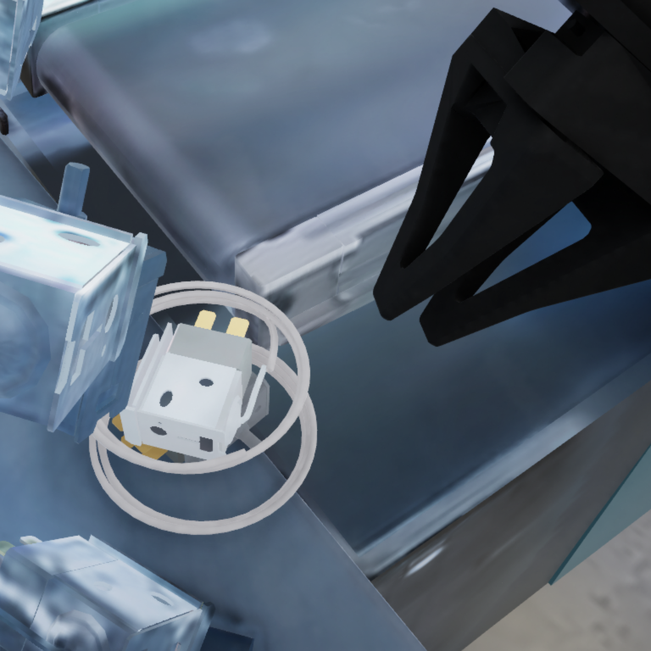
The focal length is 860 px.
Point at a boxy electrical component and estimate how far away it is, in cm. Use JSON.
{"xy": [208, 393], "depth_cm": 30.1}
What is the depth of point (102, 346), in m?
0.144
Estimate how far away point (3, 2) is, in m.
0.147
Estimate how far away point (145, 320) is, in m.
0.183
